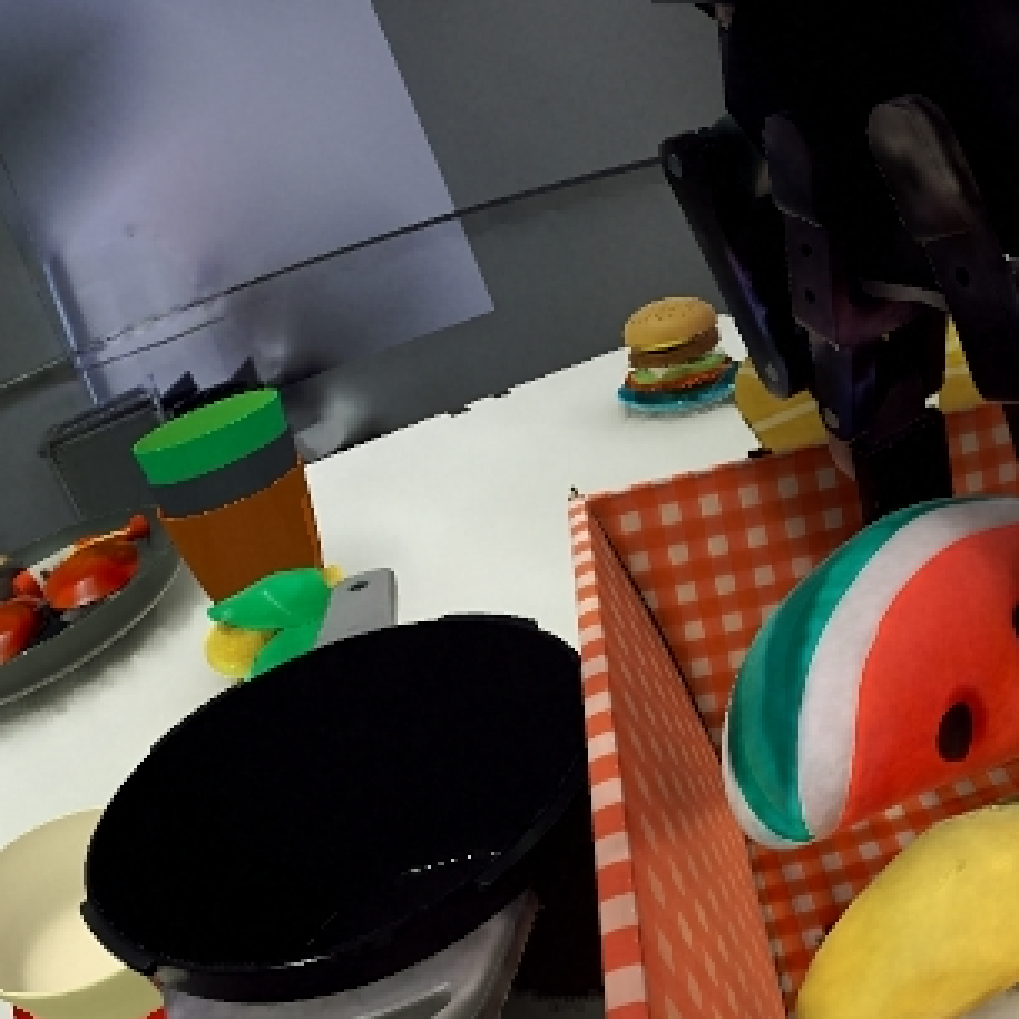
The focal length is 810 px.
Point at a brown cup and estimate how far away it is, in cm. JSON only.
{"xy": [268, 466], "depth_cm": 36.5}
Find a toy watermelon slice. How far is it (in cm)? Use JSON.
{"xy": [810, 746], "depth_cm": 10.9}
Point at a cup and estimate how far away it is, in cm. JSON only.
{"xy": [242, 432], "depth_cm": 35.2}
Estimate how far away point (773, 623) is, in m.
0.134
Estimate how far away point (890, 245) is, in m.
0.111
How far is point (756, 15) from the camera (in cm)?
10.8
